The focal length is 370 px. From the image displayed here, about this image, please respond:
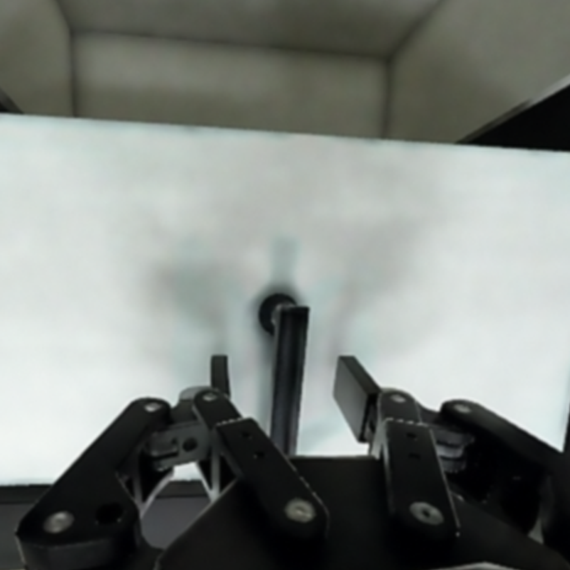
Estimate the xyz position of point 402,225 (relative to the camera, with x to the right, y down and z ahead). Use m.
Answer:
(0.052, -0.022, 0.200)

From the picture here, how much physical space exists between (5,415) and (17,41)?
0.223m

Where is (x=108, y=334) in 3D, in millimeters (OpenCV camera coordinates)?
(-83, 25, 160)

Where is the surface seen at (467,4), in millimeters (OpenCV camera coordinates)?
(113, -174, 320)

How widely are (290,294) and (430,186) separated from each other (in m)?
0.083

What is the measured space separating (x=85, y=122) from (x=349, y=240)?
127 millimetres

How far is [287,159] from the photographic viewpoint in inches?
7.35

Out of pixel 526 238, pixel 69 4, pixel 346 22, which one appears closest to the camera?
pixel 526 238

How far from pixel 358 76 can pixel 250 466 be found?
0.406m

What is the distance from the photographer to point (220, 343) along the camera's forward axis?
173 millimetres

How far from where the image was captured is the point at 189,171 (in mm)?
175

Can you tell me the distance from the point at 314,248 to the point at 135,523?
144 millimetres

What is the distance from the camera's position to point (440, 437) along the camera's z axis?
0.400 feet

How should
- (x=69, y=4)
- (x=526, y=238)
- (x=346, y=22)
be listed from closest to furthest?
(x=526, y=238) < (x=69, y=4) < (x=346, y=22)

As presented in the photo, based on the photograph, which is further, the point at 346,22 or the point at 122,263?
the point at 346,22

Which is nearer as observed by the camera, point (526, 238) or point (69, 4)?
point (526, 238)

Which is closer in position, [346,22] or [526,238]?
[526,238]

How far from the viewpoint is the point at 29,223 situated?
0.508 ft

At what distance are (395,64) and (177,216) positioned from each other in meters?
0.318

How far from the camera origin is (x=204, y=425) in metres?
0.102

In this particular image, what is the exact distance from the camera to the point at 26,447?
0.145 meters

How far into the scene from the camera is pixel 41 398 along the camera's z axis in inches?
5.87

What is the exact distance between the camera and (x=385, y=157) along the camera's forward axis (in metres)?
0.199
